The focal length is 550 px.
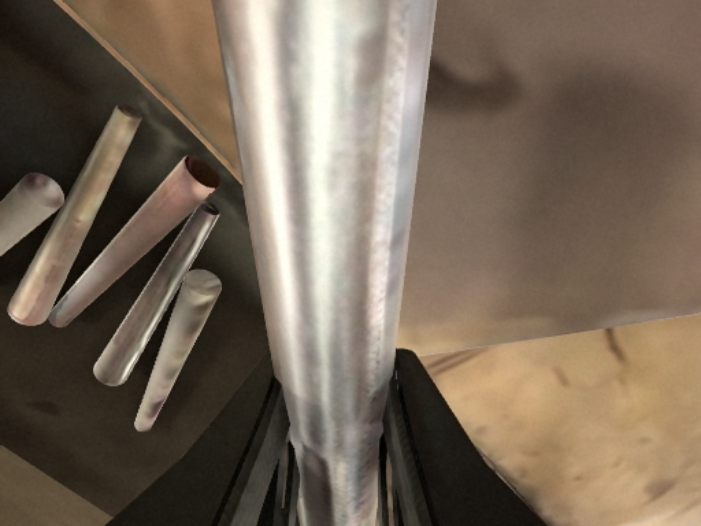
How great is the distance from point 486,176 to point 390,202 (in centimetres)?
6.5

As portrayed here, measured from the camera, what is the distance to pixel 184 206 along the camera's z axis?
0.30m

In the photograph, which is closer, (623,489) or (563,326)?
(563,326)

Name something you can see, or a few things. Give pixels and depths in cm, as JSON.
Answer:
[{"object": "pale pink tapered rod", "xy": [132, 243], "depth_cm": 31.5}]

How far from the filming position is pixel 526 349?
18.0 centimetres

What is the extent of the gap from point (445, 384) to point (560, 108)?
10.5 centimetres

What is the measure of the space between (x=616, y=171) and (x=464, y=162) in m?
0.03

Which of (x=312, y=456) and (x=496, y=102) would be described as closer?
(x=312, y=456)

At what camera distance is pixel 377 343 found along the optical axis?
7.6 cm

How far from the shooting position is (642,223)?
0.13 metres

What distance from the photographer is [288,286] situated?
0.07 meters

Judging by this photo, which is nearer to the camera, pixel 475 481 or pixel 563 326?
pixel 475 481

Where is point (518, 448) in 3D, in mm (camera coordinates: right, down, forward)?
(64, 71, 210)

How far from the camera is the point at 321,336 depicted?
72mm

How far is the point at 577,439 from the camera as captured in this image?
0.21 metres

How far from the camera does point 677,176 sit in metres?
0.12

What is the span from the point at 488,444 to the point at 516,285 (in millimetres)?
94

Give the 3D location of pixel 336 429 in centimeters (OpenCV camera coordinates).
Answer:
(-0.2, 2.6, 8.5)
